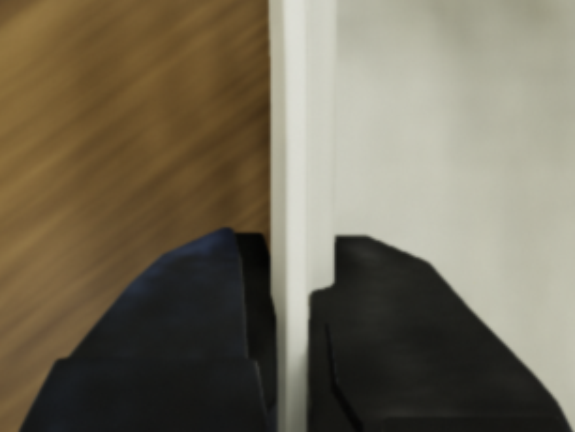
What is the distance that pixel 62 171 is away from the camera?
14.8 cm

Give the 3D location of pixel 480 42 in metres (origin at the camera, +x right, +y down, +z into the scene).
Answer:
(0.029, -0.027, 0.139)

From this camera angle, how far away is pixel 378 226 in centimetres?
14.2

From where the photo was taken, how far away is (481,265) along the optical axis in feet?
0.486

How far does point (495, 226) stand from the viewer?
0.147 m

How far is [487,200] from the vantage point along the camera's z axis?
146 mm

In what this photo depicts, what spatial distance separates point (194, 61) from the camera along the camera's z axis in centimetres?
14.8

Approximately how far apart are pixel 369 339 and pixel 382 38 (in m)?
0.071

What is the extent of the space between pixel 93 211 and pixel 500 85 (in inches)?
2.68

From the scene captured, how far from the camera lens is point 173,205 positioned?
15.3 cm

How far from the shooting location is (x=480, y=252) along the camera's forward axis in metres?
0.148

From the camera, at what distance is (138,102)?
5.82 inches

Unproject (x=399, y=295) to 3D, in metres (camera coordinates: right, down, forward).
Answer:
(0.010, 0.007, 0.083)

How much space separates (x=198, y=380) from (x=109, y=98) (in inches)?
3.51

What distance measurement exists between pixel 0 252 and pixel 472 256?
0.248 feet

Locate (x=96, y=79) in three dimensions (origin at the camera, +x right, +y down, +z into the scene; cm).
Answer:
(-3.0, -2.2, 14.5)
